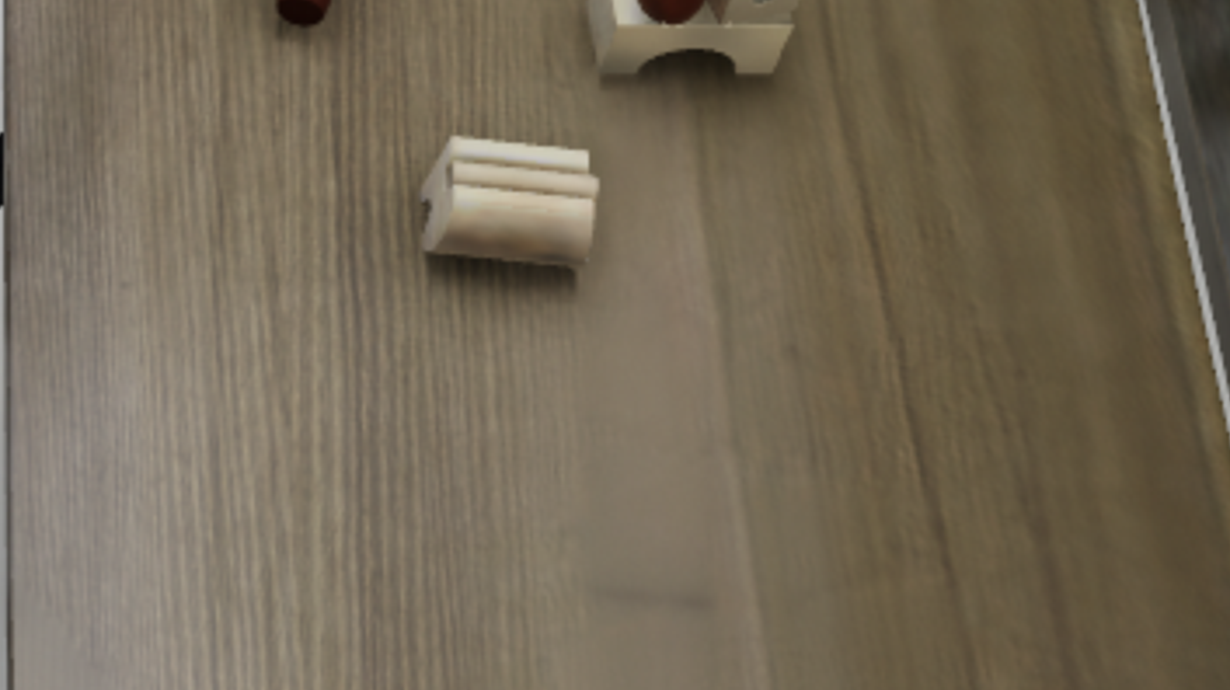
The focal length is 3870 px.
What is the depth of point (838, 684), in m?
1.20
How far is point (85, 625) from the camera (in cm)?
116.1
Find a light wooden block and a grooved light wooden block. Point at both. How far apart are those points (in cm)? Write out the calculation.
Light wooden block: pixel (618, 5), depth ~ 130.4 cm
Grooved light wooden block: pixel (482, 235), depth ~ 124.6 cm
Offset in the image plane ~ 8.5 cm
Depth offset = 130.4 - 124.6 = 5.8 cm
Straight-line distance = sqrt(offset in the image plane**2 + depth offset**2) = sqrt(8.5**2 + 5.8**2) = 10.3 cm
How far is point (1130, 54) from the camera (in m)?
1.37
